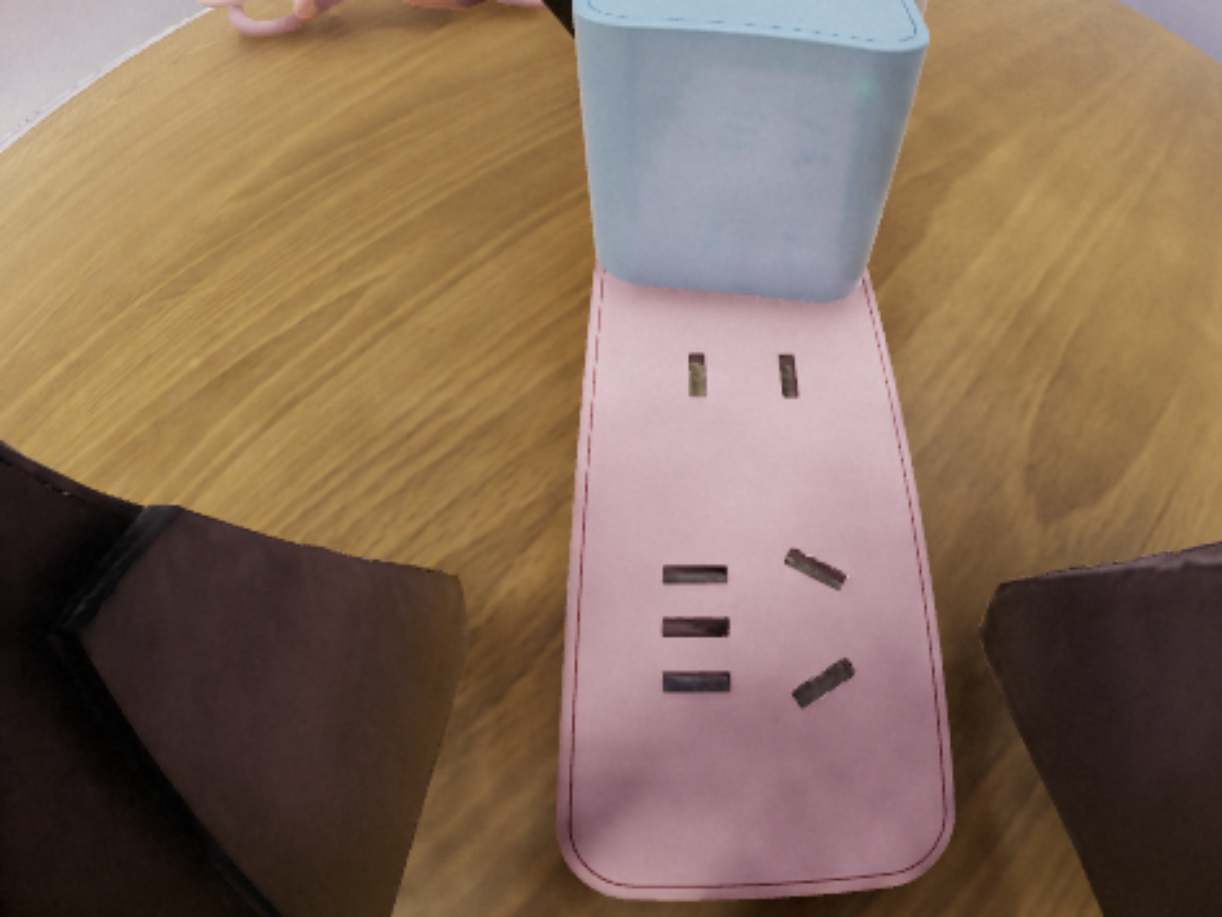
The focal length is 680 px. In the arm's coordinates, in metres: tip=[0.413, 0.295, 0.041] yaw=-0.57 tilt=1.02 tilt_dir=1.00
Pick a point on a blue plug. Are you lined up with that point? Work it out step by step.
Blue plug: pixel (728, 91)
Where the gripper would land if it went straight down: (738, 610)
Error right in the image: about -0.004 m
Error up in the image: about 0.040 m
Image right, in the arm's axes = (cos(yaw), sin(yaw)) = (cos(-0.57), sin(-0.57)) = (0.842, -0.540)
Image up, in the arm's axes = (-sin(yaw), cos(yaw)) = (0.540, 0.842)
Move = error right * image right + error up * image up = -0.004 * (0.842, -0.540) + 0.040 * (0.540, 0.842) = (0.018, 0.036) m
Target = tip + move = (0.413, 0.295) + (0.018, 0.036) = (0.431, 0.331) m
Length of the move = sqrt(0.018^2 + 0.036^2) = 0.040 m
Lined up (within 0.02 m)? 0.040 >= 0.02, so no
